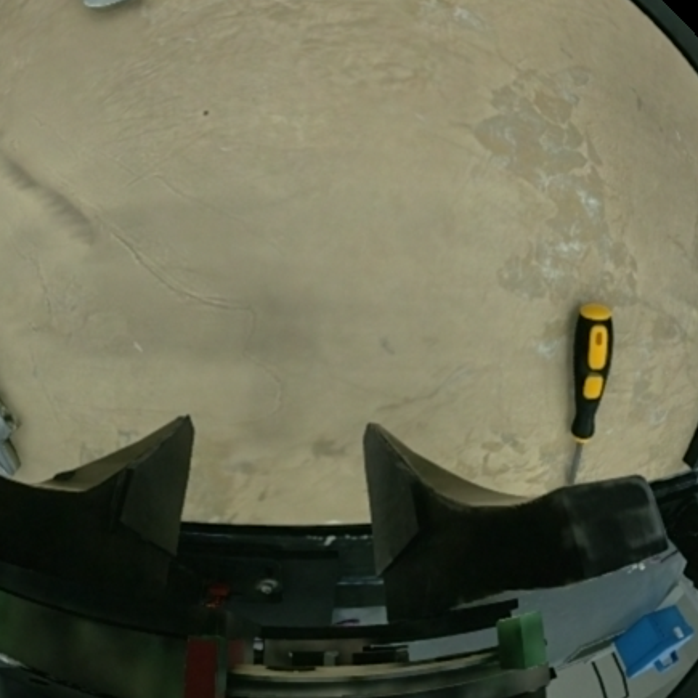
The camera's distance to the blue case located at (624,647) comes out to 46.3 centimetres.
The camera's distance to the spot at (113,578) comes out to 6.3 centimetres.
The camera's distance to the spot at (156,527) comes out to 9.1 centimetres.
